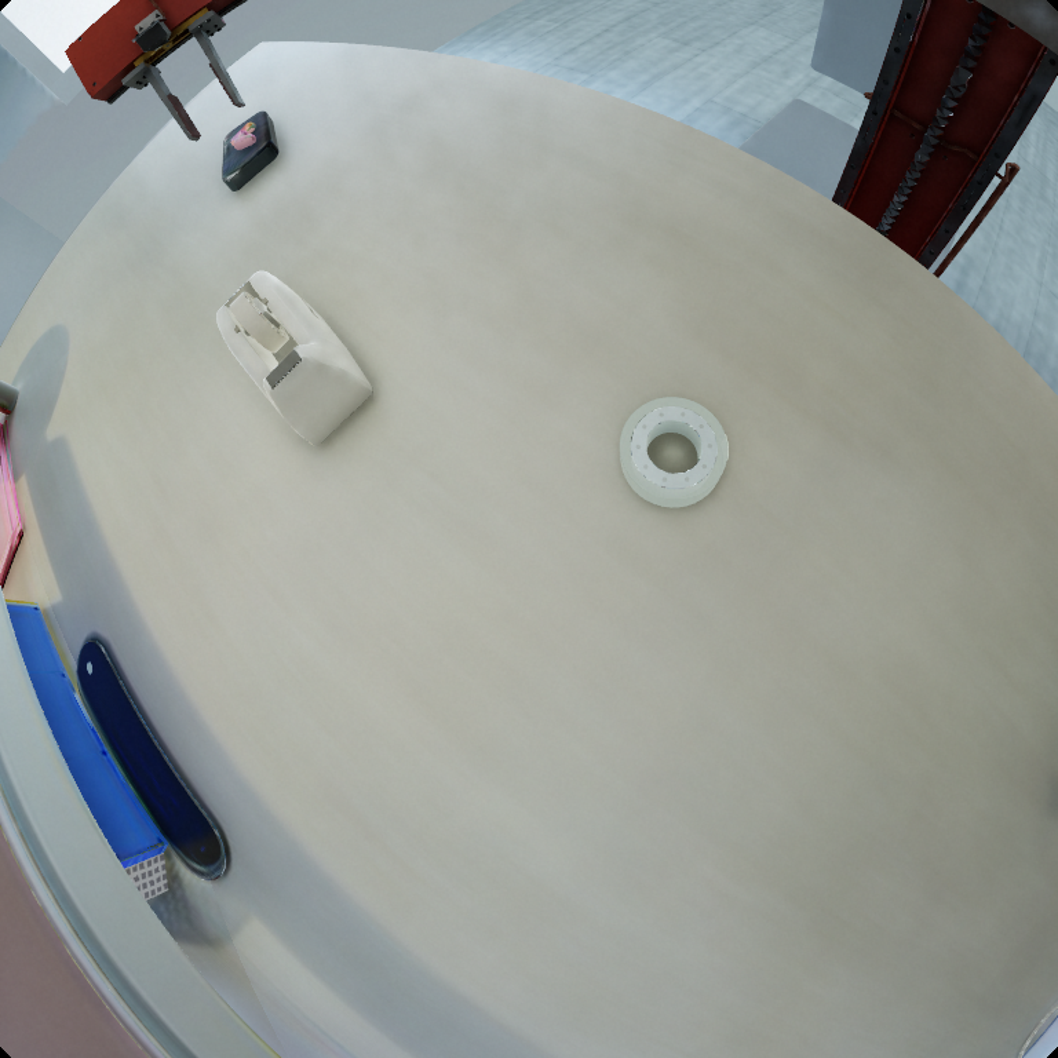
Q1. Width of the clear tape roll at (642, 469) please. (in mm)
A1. 50

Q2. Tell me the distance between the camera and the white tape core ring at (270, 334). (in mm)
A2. 245

